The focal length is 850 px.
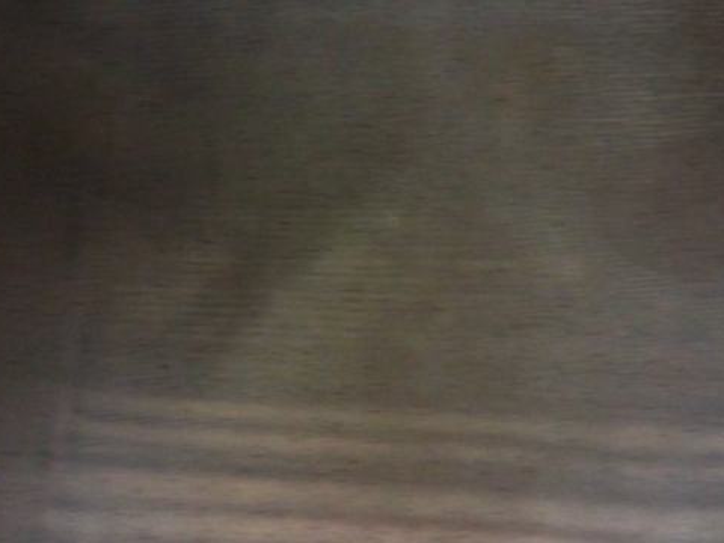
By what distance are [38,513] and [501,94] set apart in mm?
157

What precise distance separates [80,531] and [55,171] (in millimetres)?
92

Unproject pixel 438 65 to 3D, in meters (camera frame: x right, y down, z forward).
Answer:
(0.020, -0.054, 0.223)

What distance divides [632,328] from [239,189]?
0.346 feet

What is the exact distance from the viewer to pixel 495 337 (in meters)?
0.210

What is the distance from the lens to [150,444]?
0.687ft

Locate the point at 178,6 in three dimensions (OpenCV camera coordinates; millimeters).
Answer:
(-49, -71, 229)

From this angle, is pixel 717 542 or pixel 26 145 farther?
pixel 26 145

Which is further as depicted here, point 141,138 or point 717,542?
point 141,138

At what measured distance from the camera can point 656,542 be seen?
7.89 inches

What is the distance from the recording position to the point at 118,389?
0.696ft

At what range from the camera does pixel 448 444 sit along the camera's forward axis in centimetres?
20.6

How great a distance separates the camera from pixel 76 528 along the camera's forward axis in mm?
207

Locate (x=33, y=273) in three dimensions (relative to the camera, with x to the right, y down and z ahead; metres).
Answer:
(-0.084, 0.001, 0.218)

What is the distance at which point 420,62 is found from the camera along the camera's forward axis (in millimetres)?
224

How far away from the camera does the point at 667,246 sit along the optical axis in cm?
21.2

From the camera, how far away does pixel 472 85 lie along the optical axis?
0.222 meters

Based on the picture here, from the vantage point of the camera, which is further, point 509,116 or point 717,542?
point 509,116

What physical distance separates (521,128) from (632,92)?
3.1 cm

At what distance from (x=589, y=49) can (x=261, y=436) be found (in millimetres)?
131

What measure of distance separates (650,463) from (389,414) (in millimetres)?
64
